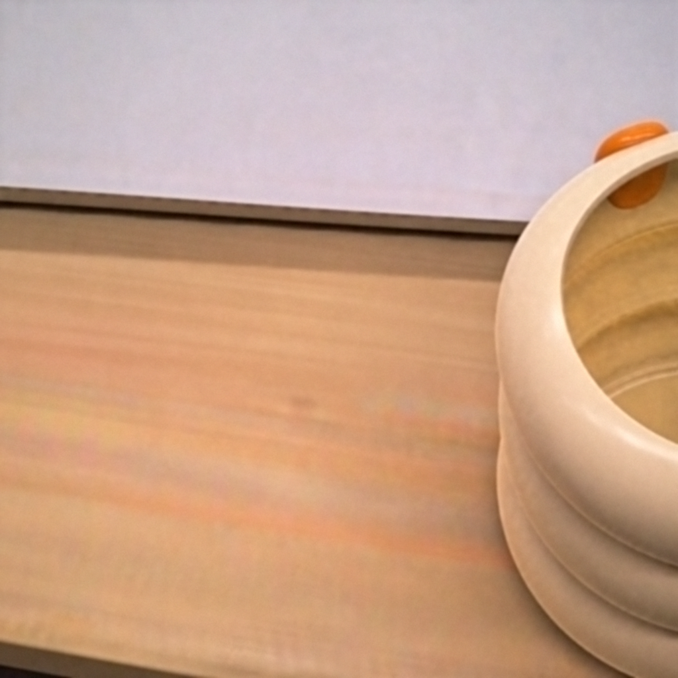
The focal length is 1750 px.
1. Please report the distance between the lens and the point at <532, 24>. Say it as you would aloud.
Forty-seven centimetres
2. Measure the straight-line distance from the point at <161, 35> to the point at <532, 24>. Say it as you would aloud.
Ten centimetres
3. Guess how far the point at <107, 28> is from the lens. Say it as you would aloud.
Forty-nine centimetres
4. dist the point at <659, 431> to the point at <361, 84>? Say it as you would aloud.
Twelve centimetres
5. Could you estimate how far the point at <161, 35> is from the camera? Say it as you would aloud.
Forty-nine centimetres
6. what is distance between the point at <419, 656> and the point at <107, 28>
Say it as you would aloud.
Twenty centimetres
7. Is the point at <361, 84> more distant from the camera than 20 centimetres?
Yes
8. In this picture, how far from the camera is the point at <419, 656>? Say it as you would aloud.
Forty-two centimetres
